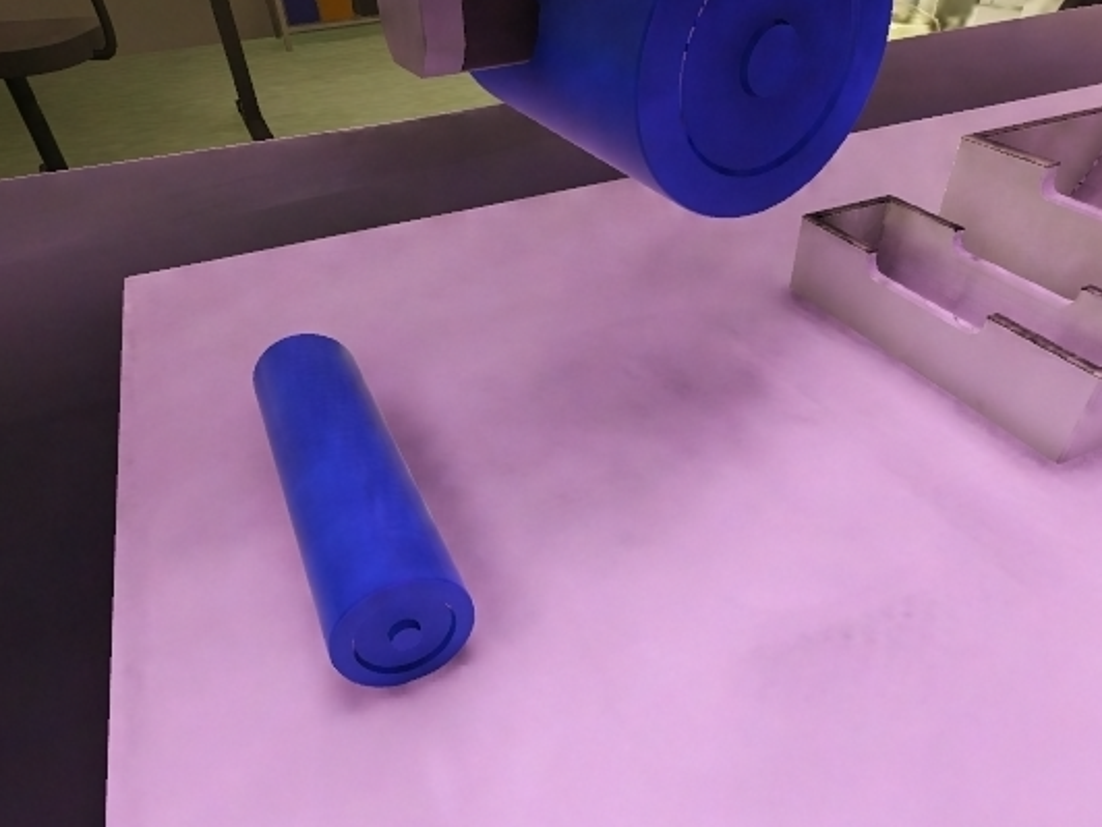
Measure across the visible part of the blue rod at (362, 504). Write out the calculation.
Real size: about 1.3 cm
Edges: (292, 528), (416, 487)
Apparent size = sqrt((416 - 292)^2 + (528 - 487)^2) = 131 px
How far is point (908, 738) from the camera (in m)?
0.066
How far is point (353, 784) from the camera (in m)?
0.065
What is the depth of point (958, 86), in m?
0.246
